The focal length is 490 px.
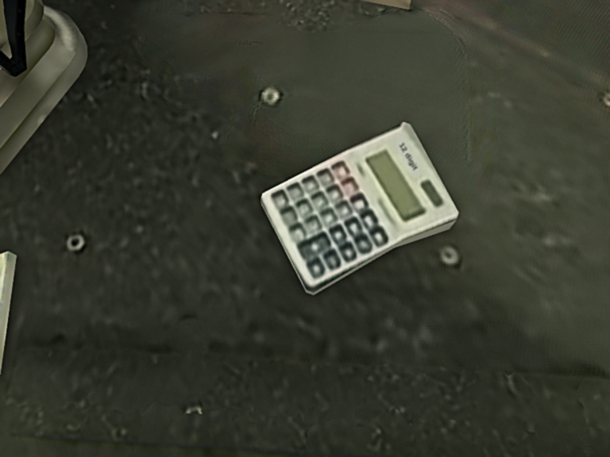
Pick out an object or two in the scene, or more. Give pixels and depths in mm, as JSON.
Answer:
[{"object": "white calculator", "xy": [312, 216], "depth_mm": 384}]

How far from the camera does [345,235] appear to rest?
1.241ft

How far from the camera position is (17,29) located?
1.267 feet

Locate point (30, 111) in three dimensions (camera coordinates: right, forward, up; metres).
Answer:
(-0.232, 0.413, 0.099)

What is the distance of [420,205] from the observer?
0.378m

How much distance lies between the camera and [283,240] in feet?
1.245

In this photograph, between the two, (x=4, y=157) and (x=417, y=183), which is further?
(x=4, y=157)

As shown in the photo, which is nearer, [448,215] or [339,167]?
[448,215]

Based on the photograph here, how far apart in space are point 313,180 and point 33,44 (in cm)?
26.5

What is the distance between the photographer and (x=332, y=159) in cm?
40.0

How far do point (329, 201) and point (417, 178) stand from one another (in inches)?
2.82

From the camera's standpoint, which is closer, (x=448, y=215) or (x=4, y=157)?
(x=448, y=215)

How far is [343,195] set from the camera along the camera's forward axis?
389 mm

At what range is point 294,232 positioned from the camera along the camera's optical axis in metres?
0.381

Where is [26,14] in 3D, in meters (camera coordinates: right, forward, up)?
(-0.225, 0.395, 0.173)

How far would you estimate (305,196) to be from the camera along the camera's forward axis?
15.38 inches

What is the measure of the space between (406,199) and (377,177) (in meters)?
0.029

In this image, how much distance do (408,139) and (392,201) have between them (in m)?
0.055
